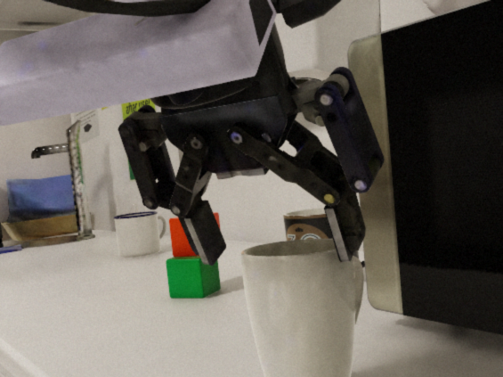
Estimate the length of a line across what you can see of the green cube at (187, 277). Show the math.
Actual size ≈ 6.9 cm
Edges: (167, 278), (219, 276)
Apparent size = √((219 − 167)² + (278 − 276)²) = 52 px
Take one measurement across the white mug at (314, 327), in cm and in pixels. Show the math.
Actual size ≈ 6.4 cm
Edges: (253, 335), (355, 322)
Apparent size = √((355 − 253)² + (335 − 322)²) = 103 px
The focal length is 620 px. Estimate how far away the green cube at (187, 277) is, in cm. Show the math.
Distance = focal length × actual size / apparent size = 620 × 6.9 / 52 = 82.3 cm
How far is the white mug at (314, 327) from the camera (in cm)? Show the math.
Distance = focal length × actual size / apparent size = 620 × 6.4 / 103 = 38.5 cm
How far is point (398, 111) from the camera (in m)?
0.506
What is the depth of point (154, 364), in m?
0.525
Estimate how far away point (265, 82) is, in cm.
30.3
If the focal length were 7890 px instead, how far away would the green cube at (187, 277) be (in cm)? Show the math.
Distance = focal length × actual size / apparent size = 7890 × 6.9 / 52 = 1046.9 cm
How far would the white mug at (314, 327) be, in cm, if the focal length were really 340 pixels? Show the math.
Distance = focal length × actual size / apparent size = 340 × 6.4 / 103 = 21.1 cm
